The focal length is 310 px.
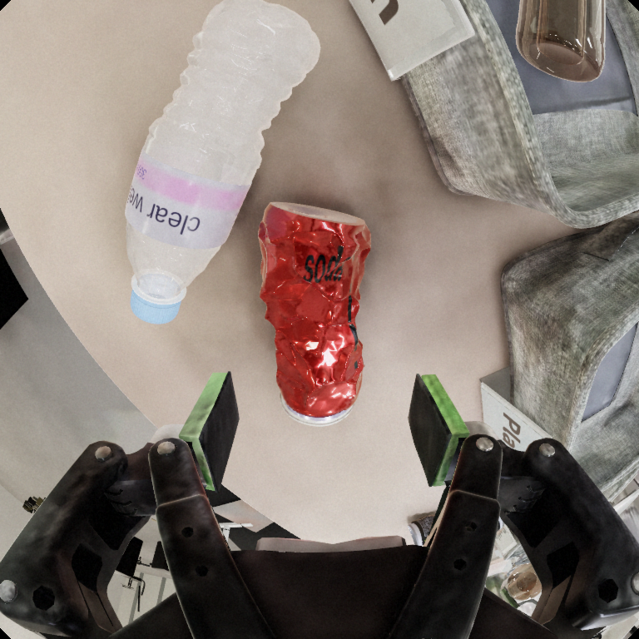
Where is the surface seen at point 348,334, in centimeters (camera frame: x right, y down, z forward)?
(1.5, 0.7, 15.7)

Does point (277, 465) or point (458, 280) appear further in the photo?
point (277, 465)

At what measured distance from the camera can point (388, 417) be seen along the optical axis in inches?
9.68

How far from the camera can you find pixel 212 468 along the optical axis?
0.263ft

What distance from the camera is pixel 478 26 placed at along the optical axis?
0.06 m

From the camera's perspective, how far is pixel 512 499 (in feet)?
0.21

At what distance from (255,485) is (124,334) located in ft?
0.72

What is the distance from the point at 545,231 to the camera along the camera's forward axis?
163 mm

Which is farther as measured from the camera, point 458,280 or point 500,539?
point 500,539

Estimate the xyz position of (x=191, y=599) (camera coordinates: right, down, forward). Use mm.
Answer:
(-20, 44, 31)

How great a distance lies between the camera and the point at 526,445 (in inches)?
7.38

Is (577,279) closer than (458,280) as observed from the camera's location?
Yes

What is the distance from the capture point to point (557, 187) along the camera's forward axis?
0.11m

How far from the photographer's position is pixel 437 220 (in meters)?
0.16

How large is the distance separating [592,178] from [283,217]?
6.54 inches

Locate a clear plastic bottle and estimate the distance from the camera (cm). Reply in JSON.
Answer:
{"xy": [170, 240], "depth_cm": 11.7}

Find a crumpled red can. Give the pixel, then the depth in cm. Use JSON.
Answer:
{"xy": [298, 265], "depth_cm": 13.0}

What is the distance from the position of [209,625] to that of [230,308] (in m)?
0.18

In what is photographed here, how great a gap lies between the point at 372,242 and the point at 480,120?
0.303 ft
